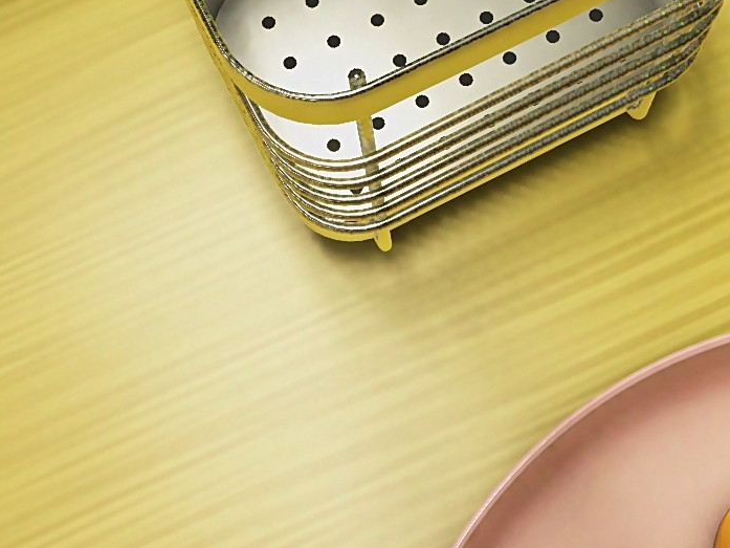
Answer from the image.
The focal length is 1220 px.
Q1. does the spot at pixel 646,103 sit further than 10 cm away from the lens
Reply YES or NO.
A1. YES

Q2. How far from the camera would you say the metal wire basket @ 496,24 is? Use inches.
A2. approximately 7.4 in

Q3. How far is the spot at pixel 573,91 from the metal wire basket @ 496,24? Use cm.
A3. approximately 5.5 cm

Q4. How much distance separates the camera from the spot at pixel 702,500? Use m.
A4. approximately 0.264 m

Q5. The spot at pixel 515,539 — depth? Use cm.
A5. approximately 25.7 cm

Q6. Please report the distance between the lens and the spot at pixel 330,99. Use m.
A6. approximately 0.187 m

